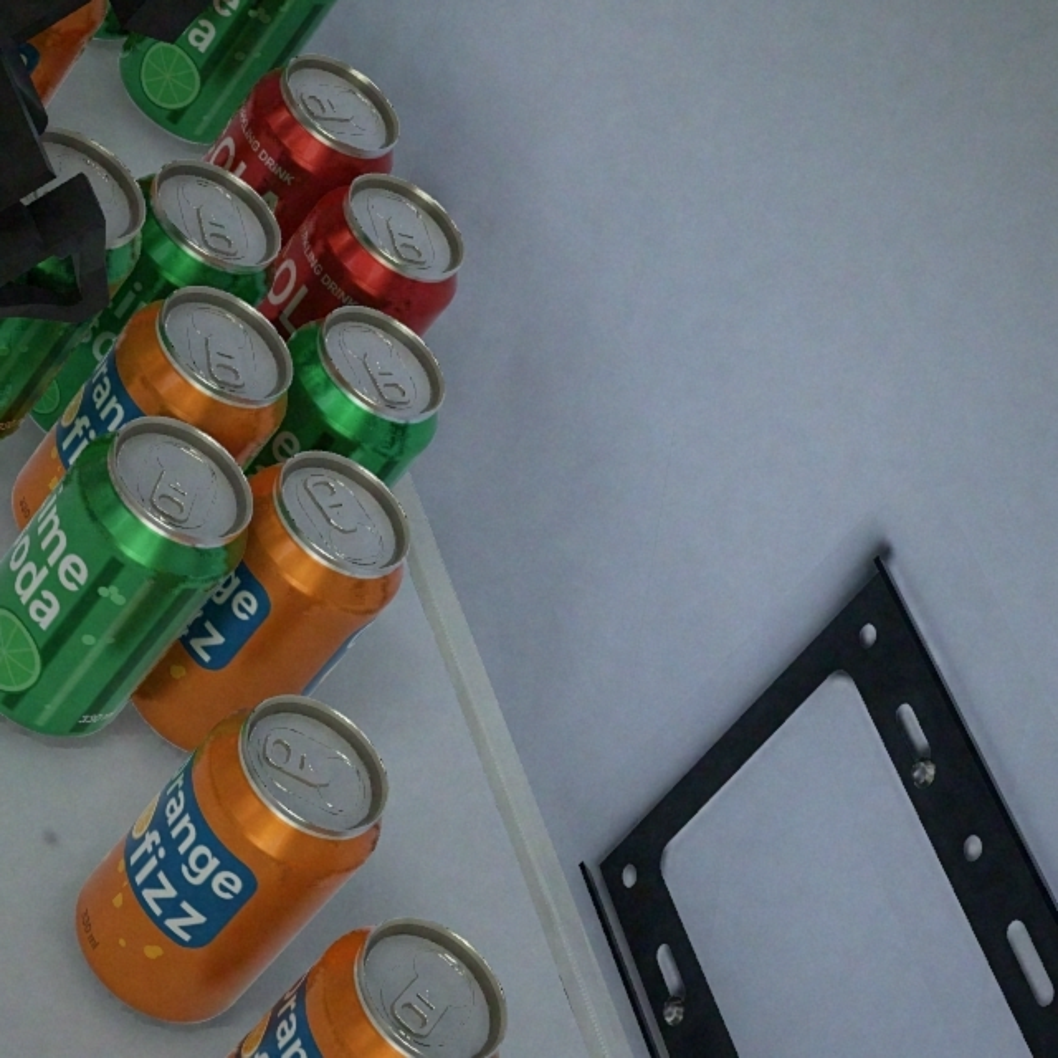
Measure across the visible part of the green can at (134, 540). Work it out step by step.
Actual span ~ 12.2 cm
Opposite edges: (5, 717), (211, 437)
Apparent span = sqrt((211 - 5)**2 + (717 - 437)**2) = 348 px
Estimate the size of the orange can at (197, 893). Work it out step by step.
Actual span ~ 12.2 cm
Opposite edges: (108, 990), (355, 724)
Apparent span = sqrt((355 - 108)**2 + (990 - 724)**2) = 363 px
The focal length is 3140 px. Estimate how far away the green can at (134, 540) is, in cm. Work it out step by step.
Depth = focal length * actual span / apparent span = 3140 * 12.2 / 348 = 110.1 cm
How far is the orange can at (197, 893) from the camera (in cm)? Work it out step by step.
Depth = focal length * actual span / apparent span = 3140 * 12.2 / 363 = 105.5 cm
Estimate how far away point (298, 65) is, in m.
1.275
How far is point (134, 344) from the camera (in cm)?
111.5
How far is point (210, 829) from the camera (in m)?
1.000
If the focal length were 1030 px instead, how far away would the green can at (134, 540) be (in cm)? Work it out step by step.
Depth = focal length * actual span / apparent span = 1030 * 12.2 / 348 = 36.1 cm
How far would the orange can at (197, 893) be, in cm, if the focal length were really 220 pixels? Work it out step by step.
Depth = focal length * actual span / apparent span = 220 * 12.2 / 363 = 7.4 cm
